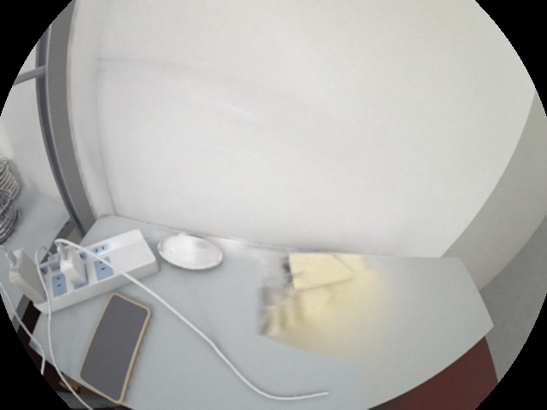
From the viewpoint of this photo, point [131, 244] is 25 cm away.
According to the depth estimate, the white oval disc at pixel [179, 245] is 28 cm from the camera.
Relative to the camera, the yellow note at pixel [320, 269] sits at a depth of 33 cm.
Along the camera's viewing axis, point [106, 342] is 14 cm out.
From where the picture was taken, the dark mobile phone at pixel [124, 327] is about 17 cm away.
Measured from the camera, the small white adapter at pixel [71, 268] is 15 cm away.
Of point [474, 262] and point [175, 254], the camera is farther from point [474, 262].
